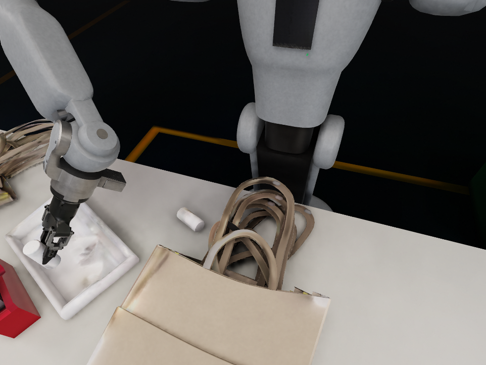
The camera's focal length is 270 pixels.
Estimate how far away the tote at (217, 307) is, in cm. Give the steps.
Real size ≈ 36.0 cm
Endpoints: (143, 268), (313, 358)
Size in pixels = √((313 − 143)² + (358 − 268)²) = 192 px
Depth = focal length × real size / size in pixels = 270 × 36.0 / 192 = 50.6 cm
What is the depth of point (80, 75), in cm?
46.2
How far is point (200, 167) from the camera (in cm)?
196.1
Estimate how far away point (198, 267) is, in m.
0.55
